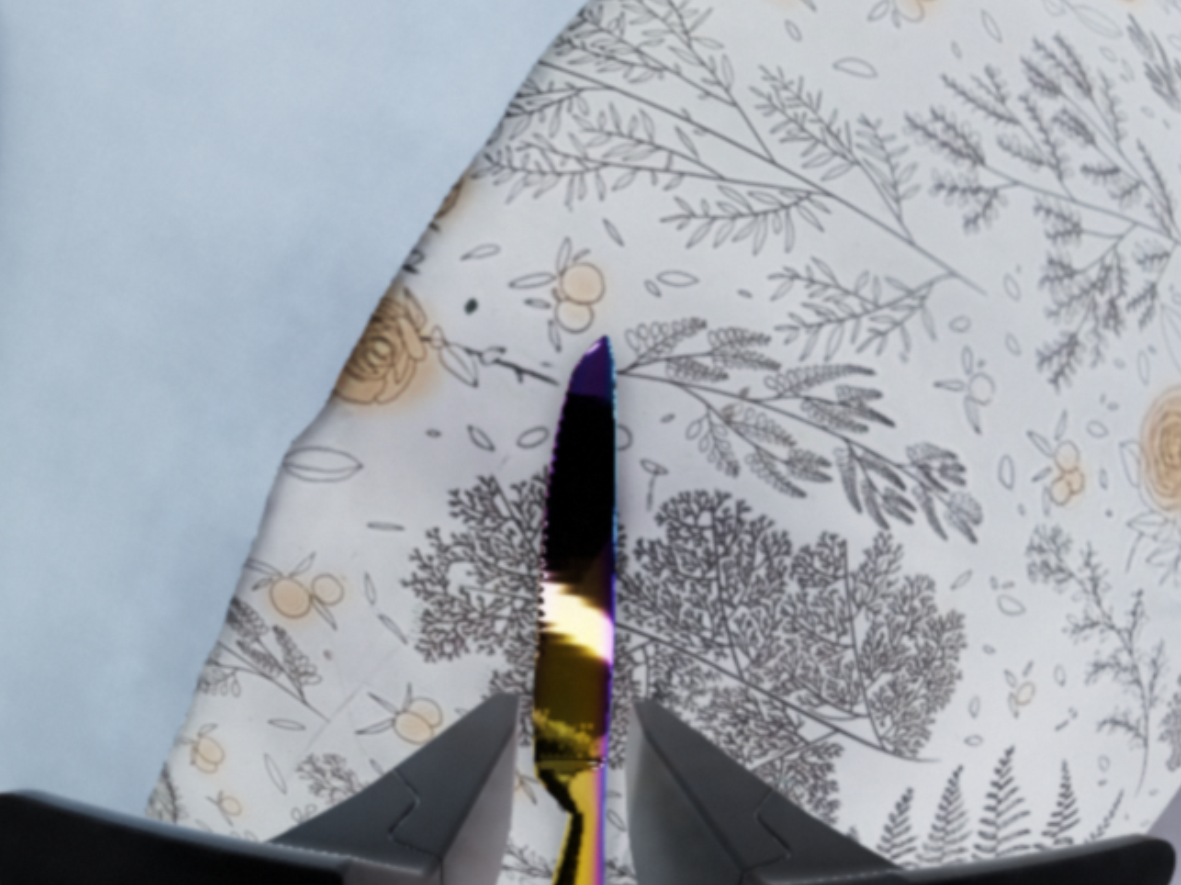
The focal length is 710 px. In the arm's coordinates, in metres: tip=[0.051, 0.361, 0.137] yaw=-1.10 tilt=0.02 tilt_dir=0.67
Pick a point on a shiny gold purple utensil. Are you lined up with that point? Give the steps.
Shiny gold purple utensil: pixel (586, 616)
Spot straight below the gripper: (569, 597)
Error right in the image: about 0.004 m
Error up in the image: about -0.005 m
Image right, in the arm's axes = (cos(yaw), sin(yaw)) = (cos(-1.10), sin(-1.10)) = (0.454, -0.891)
Image up, in the arm's axes = (-sin(yaw), cos(yaw)) = (0.891, 0.454)
Move = error right * image right + error up * image up = 0.004 * (0.454, -0.891) + (-0.005) * (0.891, 0.454) = (-0.003, -0.006) m
New position = tip + move = (0.051, 0.361) + (-0.003, -0.006) = (0.048, 0.355) m
Length of the move = sqrt((-0.003)^2 + (-0.006)^2) = 0.007 m
Lined up (within 0.02 m)? 0.007 < 0.02, so yes
